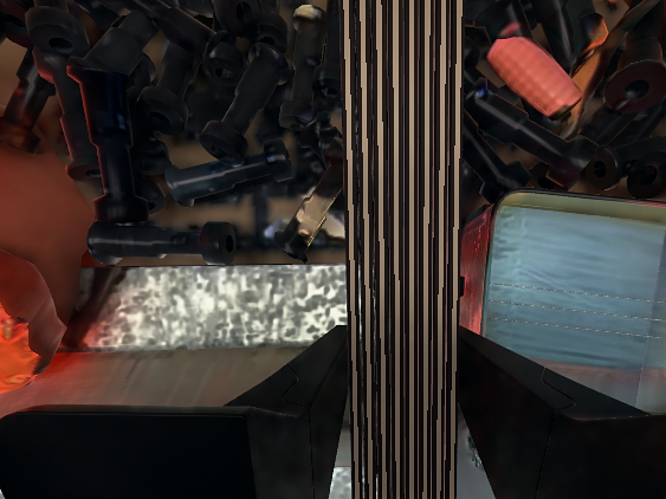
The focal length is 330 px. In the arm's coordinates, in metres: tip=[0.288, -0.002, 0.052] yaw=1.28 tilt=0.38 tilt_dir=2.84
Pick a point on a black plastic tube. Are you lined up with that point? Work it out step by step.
Black plastic tube: at (105, 108)
Going straight down, the gripper lands at: (377, 319)
Offset right in the image ≈ -0.133 m
Offset up in the image ≈ 0.103 m
Image right, in the arm's axes = (cos(yaw), sin(yaw)) = (cos(1.28), sin(1.28)) = (0.287, 0.958)
Image up, in the arm's axes = (-sin(yaw), cos(yaw)) = (-0.958, 0.287)
Move = offset right × image right + offset up × image up = -0.133 × (0.287, 0.958) + 0.103 × (-0.958, 0.287) = (-0.137, -0.098) m
Goal = tip + move = (0.288, -0.002) + (-0.137, -0.098) = (0.151, -0.100) m
Length of the move = √((-0.137)² + (-0.098)²) = 0.168 m
Lined up (within 0.02 m)? 0.168 ≥ 0.02, so no
